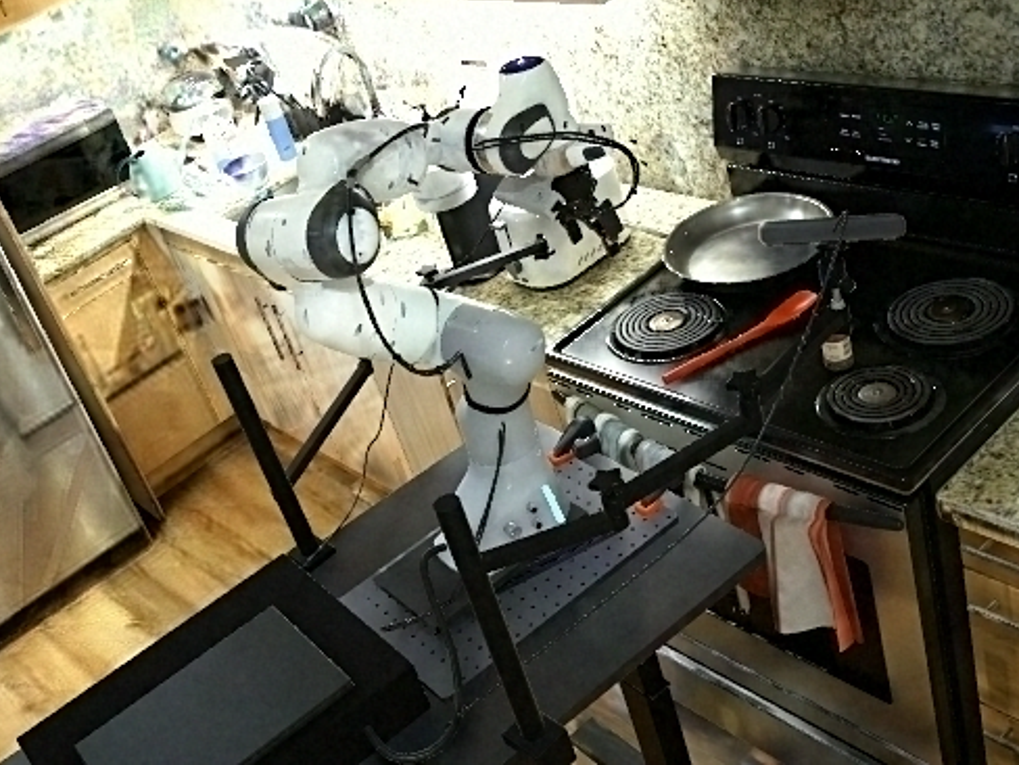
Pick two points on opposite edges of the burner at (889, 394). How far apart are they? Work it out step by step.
True size ≈ 14.7 cm
Edge pixels: (829, 403), (931, 389)
Size in the image = √((931 − 829)² + (403 − 389)²) = 103 px
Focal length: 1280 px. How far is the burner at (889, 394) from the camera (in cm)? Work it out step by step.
Distance from the camera = focal length × true size ÷ size in the image = 1280 × 14.7 ÷ 103 = 182.7 cm
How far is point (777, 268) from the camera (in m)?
2.320
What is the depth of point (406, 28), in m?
3.296
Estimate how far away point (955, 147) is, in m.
2.103
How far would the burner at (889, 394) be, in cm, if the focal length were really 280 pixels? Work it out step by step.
Distance from the camera = focal length × true size ÷ size in the image = 280 × 14.7 ÷ 103 = 40.0 cm
